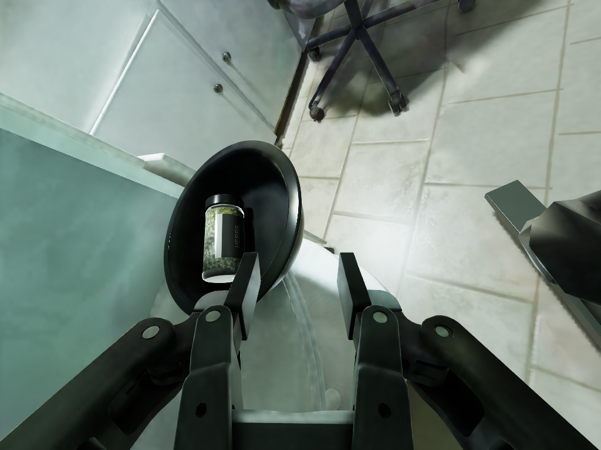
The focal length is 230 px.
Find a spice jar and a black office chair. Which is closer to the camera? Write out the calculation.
Spice jar: at (219, 239), depth ~ 23.3 cm
Black office chair: at (360, 23), depth ~ 94.5 cm
Depths: 23.3 < 94.5
Closer to the camera: spice jar
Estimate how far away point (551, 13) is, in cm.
72.9
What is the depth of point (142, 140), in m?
0.675
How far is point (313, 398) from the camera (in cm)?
18.8
